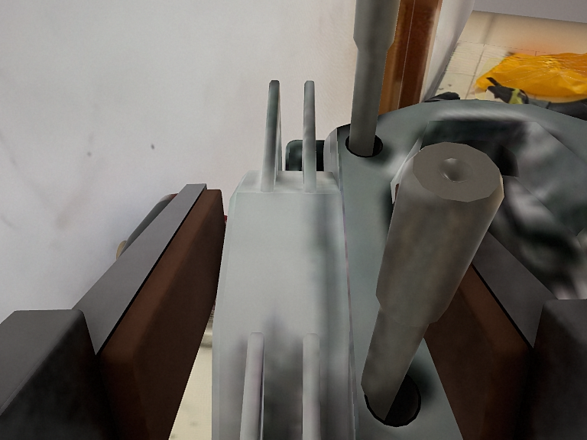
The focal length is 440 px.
pixel [515, 409] compared to pixel [287, 270], nearer - pixel [515, 409]
distance camera to pixel [231, 277] - 7 centimeters
how much farther pixel [520, 180] is than pixel [225, 383] - 4 centimeters
pixel [369, 216] observed depth - 8 centimeters
pixel [270, 411] depth value - 7 centimeters
pixel [270, 411] to pixel [520, 180] straight line - 8 centimeters
pixel [515, 409] → pixel [287, 270] length - 4 centimeters
